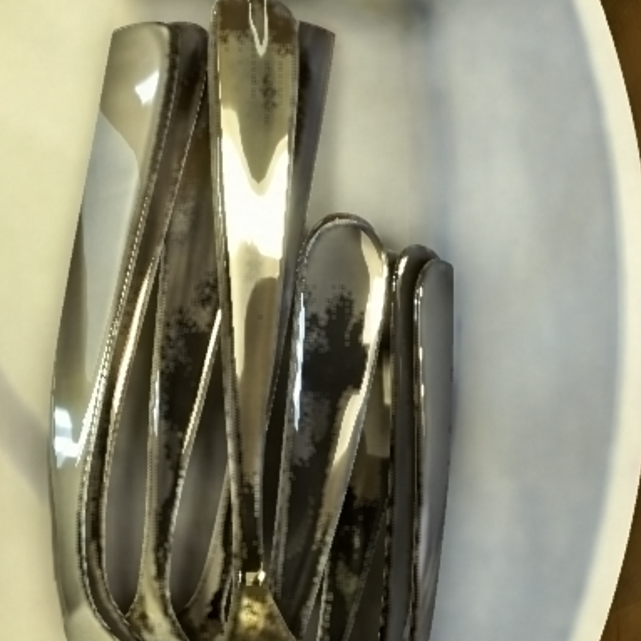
Where along the depth axis is pixel (215, 419), counting from the camera? Measure in inches.
=> 3.8 in.
Where along the depth axis is pixel (231, 238), counting from the camera? Measure in inches.
=> 3.5 in.
Where along the depth axis is pixel (625, 49), counting from the camera? Measure in inches.
=> 4.1 in.
Where along the depth axis is pixel (276, 355), counting from the camera? Measure in inches.
=> 3.6 in.
Where along the depth axis is pixel (494, 539), counting from the camera? Measure in inches.
=> 3.1 in.
Where along the depth axis is pixel (486, 5), counting from the camera? Measure in inches.
=> 3.6 in.
What depth would a depth sensor at the camera report for pixel (96, 561)? Measure in inches.
=> 3.0 in.
how far is it pixel (276, 355) to pixel (494, 539)
Measure in inches.
=> 2.0 in.
